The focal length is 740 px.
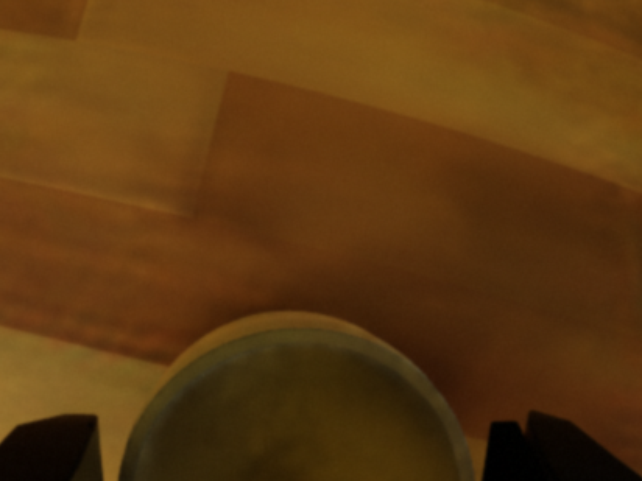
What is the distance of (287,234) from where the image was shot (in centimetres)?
14.4

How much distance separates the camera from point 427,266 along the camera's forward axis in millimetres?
147

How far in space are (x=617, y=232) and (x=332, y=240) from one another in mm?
62

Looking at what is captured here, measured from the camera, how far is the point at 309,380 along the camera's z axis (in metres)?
0.106

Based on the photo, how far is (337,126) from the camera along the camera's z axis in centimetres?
14.6

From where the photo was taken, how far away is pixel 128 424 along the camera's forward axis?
140 millimetres

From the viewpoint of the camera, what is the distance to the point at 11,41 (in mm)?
140

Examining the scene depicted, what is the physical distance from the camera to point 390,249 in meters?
0.146

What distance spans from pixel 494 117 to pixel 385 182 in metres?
0.027

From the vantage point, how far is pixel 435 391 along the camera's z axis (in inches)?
3.52

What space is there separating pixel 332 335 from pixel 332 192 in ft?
0.200

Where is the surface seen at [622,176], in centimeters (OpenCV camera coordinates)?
(6.5, -1.5, 15.2)

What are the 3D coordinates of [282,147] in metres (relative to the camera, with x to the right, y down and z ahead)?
(-0.007, -0.018, 0.145)

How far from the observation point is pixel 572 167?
151 millimetres

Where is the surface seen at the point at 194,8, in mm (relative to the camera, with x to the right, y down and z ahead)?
(-25, -47, 144)
